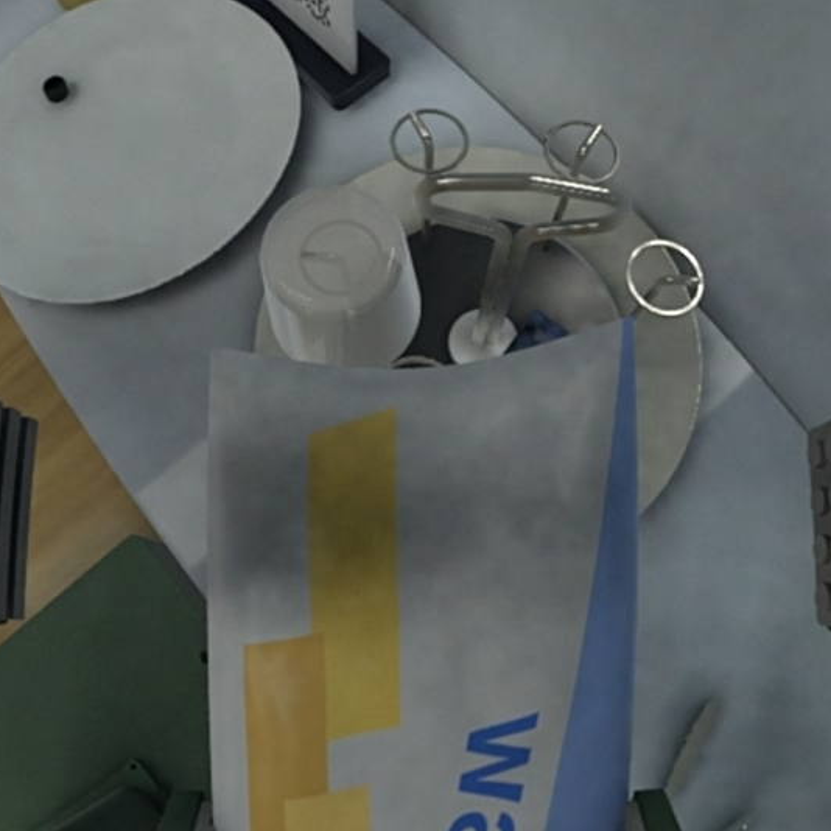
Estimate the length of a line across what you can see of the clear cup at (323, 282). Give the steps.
Real size: about 6.9 cm
Edges: (266, 294), (412, 265)
Size in the image = sqrt((412 - 266)^2 + (294 - 265)^2) = 149 px
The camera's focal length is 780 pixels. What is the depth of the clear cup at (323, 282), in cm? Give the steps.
Depth = focal length * real size / size in the image = 780 * 6.9 / 149 = 36.1 cm
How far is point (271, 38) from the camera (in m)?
0.528
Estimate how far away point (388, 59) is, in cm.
52.6
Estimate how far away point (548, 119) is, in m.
0.503
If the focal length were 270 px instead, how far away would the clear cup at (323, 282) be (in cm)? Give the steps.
Depth = focal length * real size / size in the image = 270 * 6.9 / 149 = 12.5 cm
